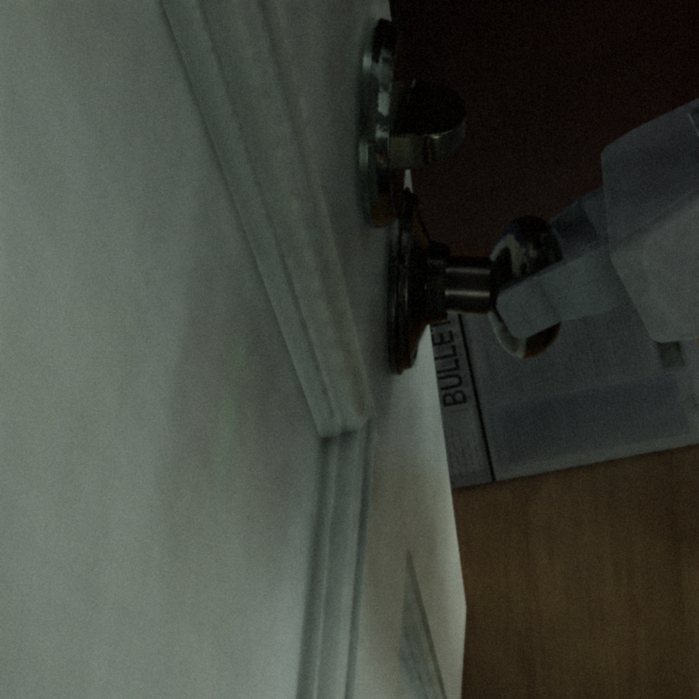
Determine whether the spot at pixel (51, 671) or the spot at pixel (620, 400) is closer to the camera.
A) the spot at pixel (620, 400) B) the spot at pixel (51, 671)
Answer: B
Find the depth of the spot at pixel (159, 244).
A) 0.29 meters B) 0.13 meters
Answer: A
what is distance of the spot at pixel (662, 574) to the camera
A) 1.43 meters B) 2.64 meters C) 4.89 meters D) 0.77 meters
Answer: A
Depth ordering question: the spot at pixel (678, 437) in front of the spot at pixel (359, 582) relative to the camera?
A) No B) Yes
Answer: A
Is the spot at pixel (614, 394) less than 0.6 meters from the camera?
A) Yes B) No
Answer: B
